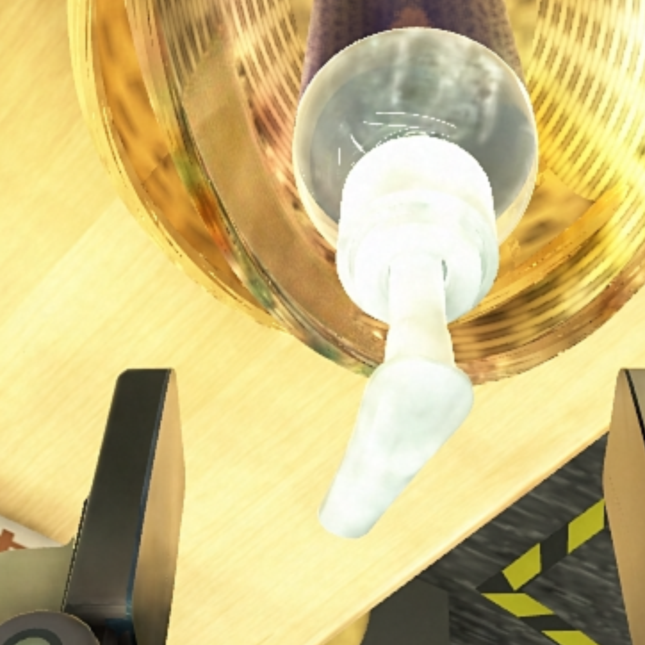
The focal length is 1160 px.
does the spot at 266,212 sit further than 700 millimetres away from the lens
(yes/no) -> no
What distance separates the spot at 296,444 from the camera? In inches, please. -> 18.2 inches
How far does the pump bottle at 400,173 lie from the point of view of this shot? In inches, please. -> 7.3 inches
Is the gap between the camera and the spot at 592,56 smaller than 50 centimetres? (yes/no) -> yes
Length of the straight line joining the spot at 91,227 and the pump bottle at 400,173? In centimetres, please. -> 24.1 centimetres
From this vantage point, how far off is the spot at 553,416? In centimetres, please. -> 44.7 centimetres
